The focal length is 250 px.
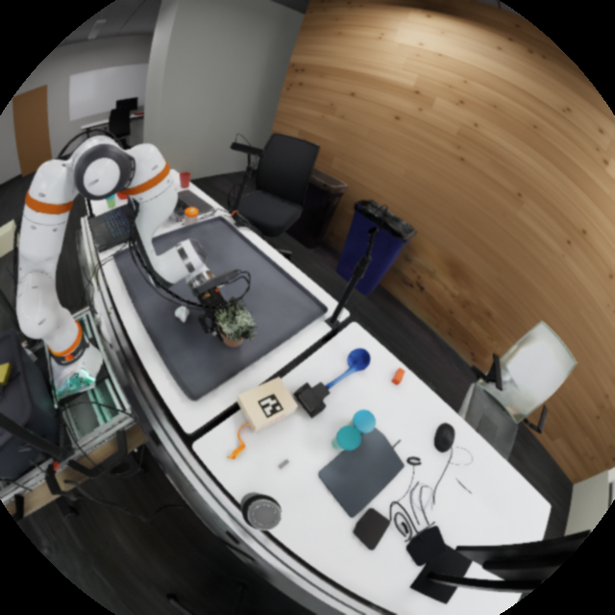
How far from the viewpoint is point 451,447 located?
695 millimetres

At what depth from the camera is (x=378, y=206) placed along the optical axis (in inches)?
80.69

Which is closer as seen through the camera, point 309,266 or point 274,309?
point 274,309

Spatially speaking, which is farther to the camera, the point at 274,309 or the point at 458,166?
the point at 458,166

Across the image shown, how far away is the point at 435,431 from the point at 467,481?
256 mm

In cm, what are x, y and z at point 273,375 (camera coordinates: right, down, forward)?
(-10.7, 21.3, 76.2)

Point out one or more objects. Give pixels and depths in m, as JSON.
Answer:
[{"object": "wooden box", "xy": [264, 405], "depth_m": 0.633}, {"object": "potted plant", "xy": [234, 329], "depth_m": 0.700}, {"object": "small black slab", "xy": [370, 528], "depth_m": 0.485}, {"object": "dark rounded rectangular slab", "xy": [358, 479], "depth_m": 0.591}]

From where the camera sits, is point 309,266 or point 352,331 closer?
point 352,331

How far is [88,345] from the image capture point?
530 mm

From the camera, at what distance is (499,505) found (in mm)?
555

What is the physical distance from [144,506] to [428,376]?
2200 millimetres

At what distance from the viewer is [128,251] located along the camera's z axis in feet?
3.011

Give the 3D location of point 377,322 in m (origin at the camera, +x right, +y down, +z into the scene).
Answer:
(0.614, 0.131, 2.140)

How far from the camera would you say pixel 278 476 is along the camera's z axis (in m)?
0.563

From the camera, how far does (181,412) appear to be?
59.7 cm

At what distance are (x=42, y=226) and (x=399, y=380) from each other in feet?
3.567

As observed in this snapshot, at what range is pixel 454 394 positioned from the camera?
181.1 cm

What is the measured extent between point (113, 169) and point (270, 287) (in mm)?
756
